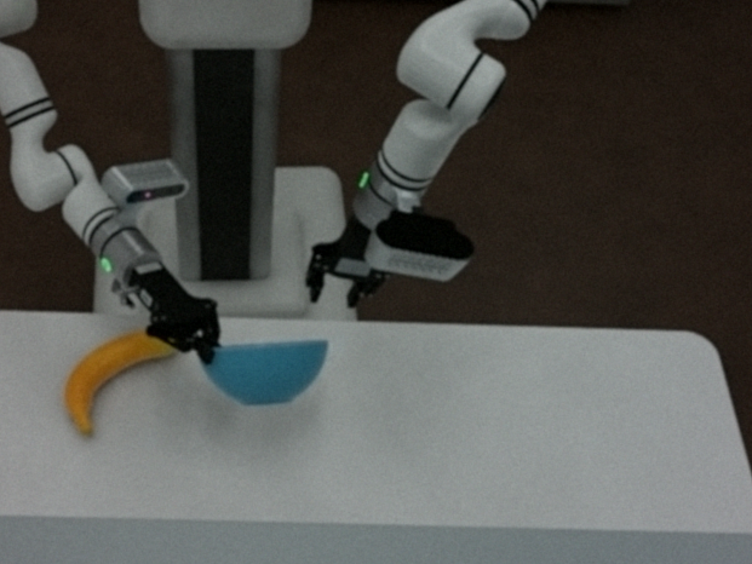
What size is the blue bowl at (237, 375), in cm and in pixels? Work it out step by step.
Physical size: about 12.4 cm
Edge pixels: (207, 377), (320, 370)
Size in the image = sqrt((320 - 207)^2 + (377 - 370)^2) = 113 px
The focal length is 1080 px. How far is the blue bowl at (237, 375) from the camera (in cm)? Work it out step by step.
Depth = focal length * physical size / size in the image = 1080 * 12.4 / 113 = 118.5 cm
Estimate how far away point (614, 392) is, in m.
1.404
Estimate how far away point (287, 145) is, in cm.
268.8
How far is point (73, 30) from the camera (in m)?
2.905
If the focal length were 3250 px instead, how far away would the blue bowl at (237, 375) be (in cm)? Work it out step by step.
Depth = focal length * physical size / size in the image = 3250 * 12.4 / 113 = 356.6 cm
